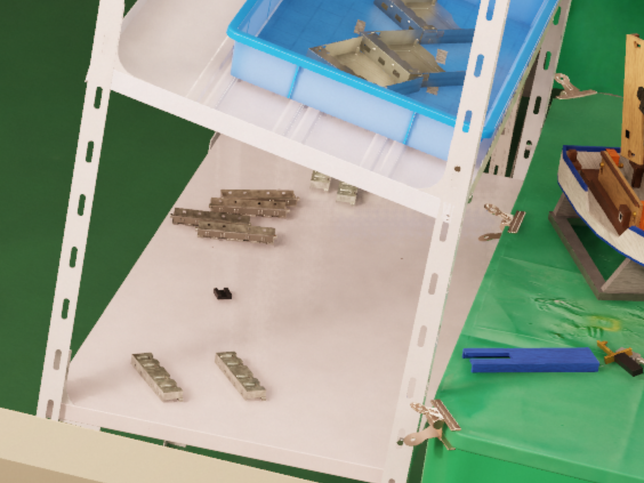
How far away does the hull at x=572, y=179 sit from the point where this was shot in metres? 4.8 m
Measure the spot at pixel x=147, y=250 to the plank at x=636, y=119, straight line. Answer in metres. 0.7 m
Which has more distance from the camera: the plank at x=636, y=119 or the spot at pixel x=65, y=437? the plank at x=636, y=119
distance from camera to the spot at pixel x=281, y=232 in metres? 5.0 m
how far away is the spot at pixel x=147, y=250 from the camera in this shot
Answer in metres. 4.9 m
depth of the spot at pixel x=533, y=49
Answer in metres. 4.6 m
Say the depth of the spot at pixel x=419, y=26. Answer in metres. 4.7 m
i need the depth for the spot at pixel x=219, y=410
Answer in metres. 4.5 m
